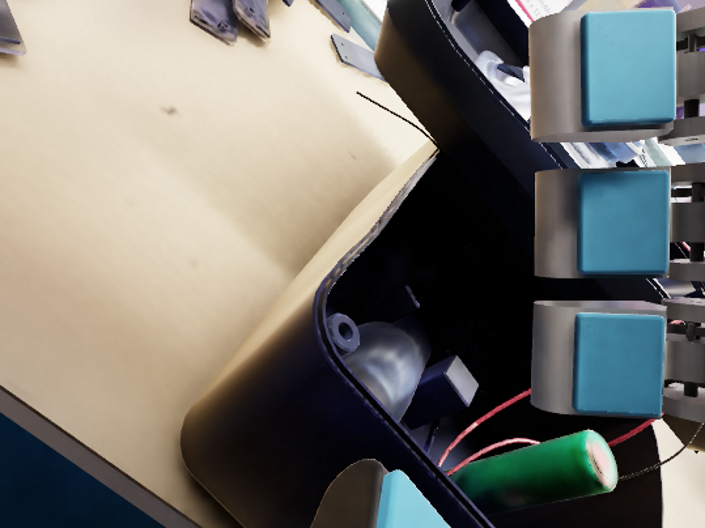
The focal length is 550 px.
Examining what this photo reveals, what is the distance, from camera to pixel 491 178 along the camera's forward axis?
20.3cm

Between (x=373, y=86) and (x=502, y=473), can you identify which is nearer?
(x=502, y=473)

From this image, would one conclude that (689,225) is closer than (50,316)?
Yes

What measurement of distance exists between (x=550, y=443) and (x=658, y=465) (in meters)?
0.048

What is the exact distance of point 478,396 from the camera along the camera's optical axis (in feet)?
0.978

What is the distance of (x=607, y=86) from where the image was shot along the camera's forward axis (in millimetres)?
108

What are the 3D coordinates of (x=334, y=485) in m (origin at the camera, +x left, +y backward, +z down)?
(0.004, -0.112, 0.045)

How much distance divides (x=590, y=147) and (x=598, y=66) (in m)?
0.133

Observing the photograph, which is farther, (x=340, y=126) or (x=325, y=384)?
(x=340, y=126)

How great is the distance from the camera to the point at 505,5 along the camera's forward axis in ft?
0.989

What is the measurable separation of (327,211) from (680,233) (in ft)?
0.632

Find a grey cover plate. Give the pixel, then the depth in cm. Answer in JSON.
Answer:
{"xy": [335, 13], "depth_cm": 41.7}

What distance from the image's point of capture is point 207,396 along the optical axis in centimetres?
16.5

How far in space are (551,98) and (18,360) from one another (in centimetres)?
15.3

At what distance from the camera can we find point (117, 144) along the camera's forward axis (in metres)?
0.217

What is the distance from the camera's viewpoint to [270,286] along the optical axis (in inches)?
9.30

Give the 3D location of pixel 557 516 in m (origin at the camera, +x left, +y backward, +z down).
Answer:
(-0.080, -0.211, 0.098)

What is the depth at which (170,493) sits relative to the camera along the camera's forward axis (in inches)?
6.53
